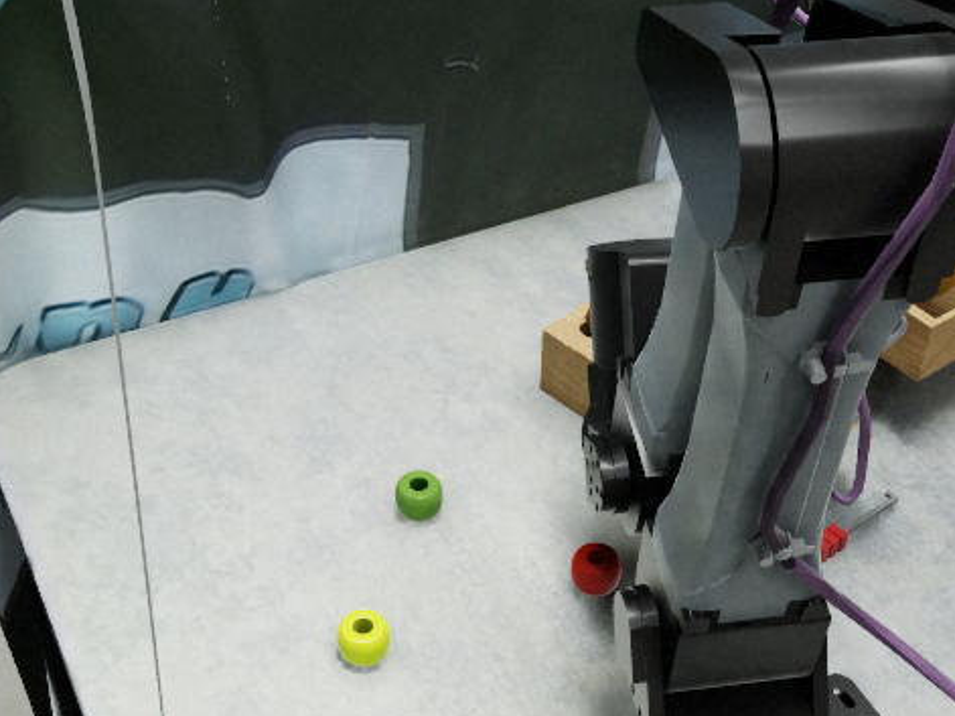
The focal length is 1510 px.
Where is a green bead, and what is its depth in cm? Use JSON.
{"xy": [422, 495], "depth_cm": 88.1}
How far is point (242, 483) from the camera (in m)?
0.916
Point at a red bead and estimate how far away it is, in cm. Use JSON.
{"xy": [586, 577], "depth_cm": 83.9}
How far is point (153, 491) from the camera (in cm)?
91.1
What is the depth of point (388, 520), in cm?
89.4
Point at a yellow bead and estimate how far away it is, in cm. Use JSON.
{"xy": [368, 635], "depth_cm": 80.4}
